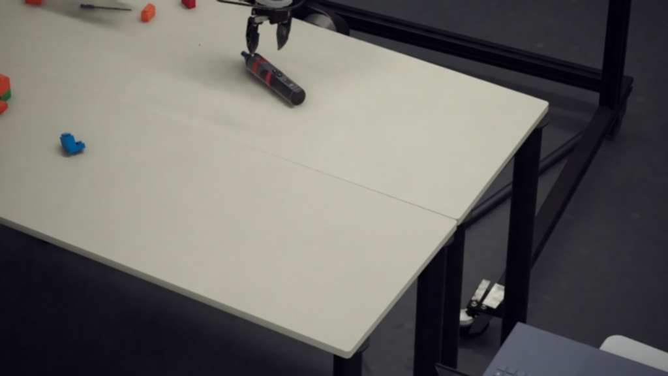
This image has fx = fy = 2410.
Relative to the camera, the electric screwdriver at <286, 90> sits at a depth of 447 centimetres.
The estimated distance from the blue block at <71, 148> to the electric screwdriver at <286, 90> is 42 centimetres.
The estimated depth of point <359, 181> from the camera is 431 centimetres.
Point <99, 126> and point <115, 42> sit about 27 centimetres from each other.
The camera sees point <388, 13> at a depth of 608 centimetres.
